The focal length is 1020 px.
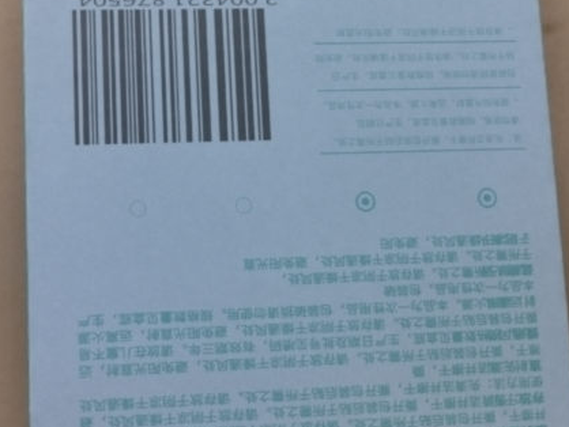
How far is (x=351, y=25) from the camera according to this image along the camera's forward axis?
13.7cm

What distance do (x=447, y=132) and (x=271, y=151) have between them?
2.4 centimetres

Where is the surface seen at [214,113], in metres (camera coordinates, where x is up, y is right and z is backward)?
(0.013, -0.009, -0.132)

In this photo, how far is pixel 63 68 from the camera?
131mm

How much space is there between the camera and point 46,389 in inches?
4.90

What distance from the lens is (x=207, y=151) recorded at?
13.2 cm

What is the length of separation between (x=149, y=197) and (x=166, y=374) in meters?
0.02

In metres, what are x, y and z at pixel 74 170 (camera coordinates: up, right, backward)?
(0.005, -0.027, -0.129)

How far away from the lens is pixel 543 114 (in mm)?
139

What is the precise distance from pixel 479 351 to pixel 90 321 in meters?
0.05

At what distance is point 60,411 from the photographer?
0.12m

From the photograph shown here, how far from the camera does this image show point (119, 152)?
0.13 meters

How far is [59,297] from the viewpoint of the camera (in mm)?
126

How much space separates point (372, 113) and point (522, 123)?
21 millimetres

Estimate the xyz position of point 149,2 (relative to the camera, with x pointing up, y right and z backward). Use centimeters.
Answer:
(2.8, -1.8, -13.4)

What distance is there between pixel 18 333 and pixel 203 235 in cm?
4.4

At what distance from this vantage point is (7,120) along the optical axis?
0.527ft

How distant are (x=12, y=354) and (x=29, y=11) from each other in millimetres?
55
